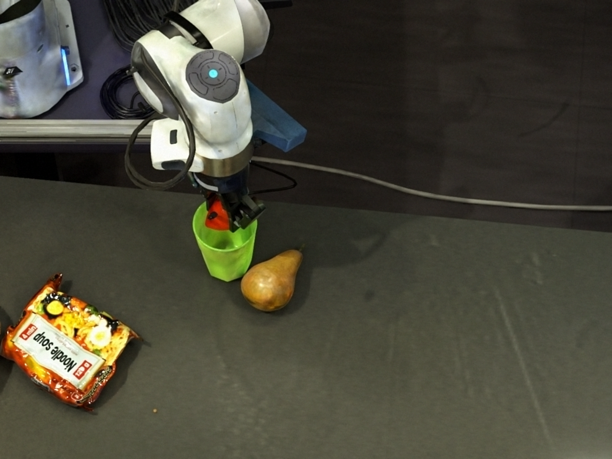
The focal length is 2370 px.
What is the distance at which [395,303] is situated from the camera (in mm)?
3263

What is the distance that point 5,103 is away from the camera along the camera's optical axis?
3.466 m

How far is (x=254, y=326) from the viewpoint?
3.247 m

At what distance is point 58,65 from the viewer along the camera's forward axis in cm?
345.6

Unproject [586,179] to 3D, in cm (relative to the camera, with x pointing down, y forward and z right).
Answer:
(-9.4, 442.1, 52.4)

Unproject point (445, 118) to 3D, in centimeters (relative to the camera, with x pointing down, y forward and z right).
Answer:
(-21.0, 448.7, 26.4)

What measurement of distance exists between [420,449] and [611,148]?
4.706 ft

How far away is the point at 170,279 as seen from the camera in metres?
3.283

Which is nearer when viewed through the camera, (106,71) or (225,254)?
(225,254)

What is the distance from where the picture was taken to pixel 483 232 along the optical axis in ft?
10.887

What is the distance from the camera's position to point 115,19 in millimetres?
3572

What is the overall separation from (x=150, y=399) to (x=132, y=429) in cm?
4.9

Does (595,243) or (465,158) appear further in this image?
(465,158)

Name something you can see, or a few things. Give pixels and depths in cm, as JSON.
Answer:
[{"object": "pear", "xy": [268, 284], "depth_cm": 320.9}]

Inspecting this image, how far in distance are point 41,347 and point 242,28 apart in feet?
1.775

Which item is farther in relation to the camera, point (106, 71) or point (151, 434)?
point (106, 71)

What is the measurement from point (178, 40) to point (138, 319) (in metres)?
0.484

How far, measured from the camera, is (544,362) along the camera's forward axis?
10.561 feet
